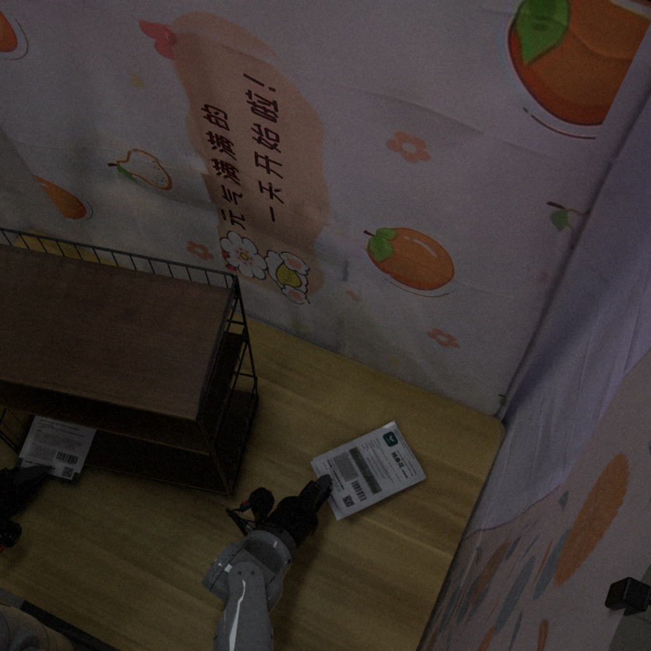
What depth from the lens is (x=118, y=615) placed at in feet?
4.442

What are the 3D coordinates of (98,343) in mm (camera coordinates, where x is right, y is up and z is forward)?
(-296, -24, 1083)

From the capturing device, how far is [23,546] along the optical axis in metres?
1.400

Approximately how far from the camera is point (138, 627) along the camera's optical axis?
1.346 meters

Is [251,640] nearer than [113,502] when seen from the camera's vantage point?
Yes

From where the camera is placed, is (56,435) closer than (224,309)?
No

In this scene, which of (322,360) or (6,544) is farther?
(322,360)

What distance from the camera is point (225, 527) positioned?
1.412 meters

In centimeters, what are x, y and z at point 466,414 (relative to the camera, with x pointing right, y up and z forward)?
(25.4, -16.0, 149.2)

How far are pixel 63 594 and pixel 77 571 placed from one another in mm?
40

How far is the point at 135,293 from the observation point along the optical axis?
43.80 inches

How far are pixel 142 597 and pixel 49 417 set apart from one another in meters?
0.375

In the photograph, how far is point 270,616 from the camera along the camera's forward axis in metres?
1.353

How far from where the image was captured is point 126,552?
4.576ft

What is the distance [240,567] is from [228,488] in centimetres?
21.6

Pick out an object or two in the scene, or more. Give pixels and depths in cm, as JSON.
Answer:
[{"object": "rack", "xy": [148, 339], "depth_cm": 108.5}]

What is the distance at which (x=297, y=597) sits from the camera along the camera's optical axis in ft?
4.476

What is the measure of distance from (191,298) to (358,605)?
1.971 ft
